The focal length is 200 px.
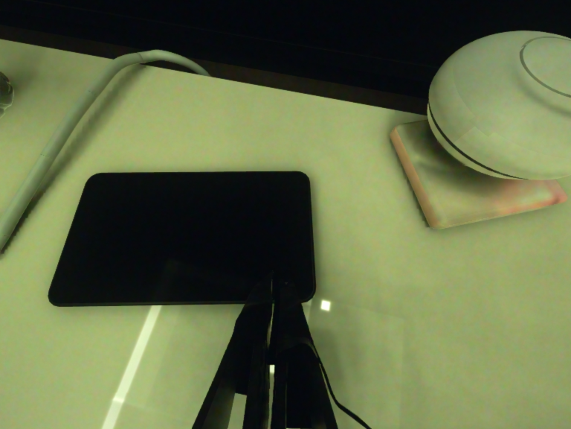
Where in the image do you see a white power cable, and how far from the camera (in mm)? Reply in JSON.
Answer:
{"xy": [61, 131], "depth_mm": 140}

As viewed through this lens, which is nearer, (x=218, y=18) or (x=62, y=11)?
(x=218, y=18)

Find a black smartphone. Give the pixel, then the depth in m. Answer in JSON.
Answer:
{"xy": [221, 214], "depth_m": 0.128}

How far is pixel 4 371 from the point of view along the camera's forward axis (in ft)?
0.351

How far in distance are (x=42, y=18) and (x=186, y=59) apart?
22.7cm

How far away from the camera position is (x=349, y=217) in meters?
0.136

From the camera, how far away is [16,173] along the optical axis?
0.145 meters

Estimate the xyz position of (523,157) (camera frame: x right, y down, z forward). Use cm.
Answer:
(11.1, -2.6, 9.1)

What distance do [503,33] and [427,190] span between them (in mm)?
87

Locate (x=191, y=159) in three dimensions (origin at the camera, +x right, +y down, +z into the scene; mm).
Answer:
(-72, -43, 150)

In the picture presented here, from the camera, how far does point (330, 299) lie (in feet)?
0.392

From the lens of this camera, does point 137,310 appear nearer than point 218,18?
Yes

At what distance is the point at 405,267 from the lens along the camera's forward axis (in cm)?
12.6

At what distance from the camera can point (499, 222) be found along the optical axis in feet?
0.445

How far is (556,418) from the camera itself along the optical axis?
0.335 feet

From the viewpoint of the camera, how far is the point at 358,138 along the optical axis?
0.515 ft

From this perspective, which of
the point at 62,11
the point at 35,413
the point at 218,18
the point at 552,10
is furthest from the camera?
the point at 62,11

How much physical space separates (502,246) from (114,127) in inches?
11.84

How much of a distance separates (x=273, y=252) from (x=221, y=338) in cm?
5.7
